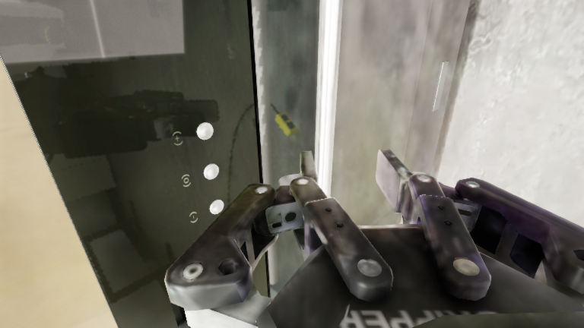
Before approaching pixel (366,165), the arm must first move 7.2 cm to the right and 8.7 cm down.
With the gripper as reference, pixel (189,161) sits to the left.
The gap between the jaw tips and pixel (426,69) is about 33.0 cm.
Counting only the direction the gripper points, pixel (366,165) is ahead of the jaw tips by 17.6 cm.
For the fingertips to be even with pixel (189,161), the arm must advance 1.2 cm.
